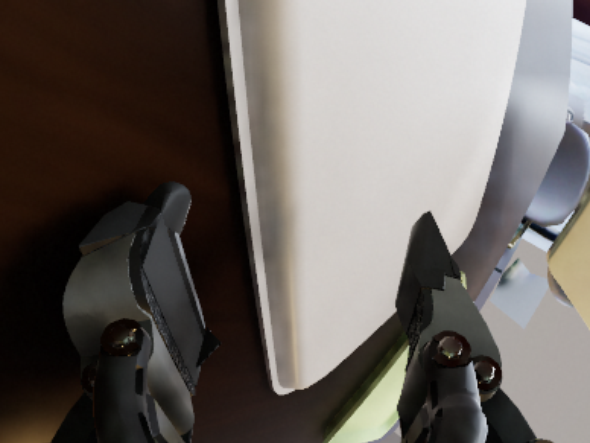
estimated 3D distance, point (x=234, y=235) to the white tray at (x=338, y=124): 5.2 cm
estimated 3D distance, point (x=196, y=401) to point (x=312, y=37): 16.2 cm
estimated 3D distance, point (x=234, y=160) to point (x=277, y=131): 1.8 cm
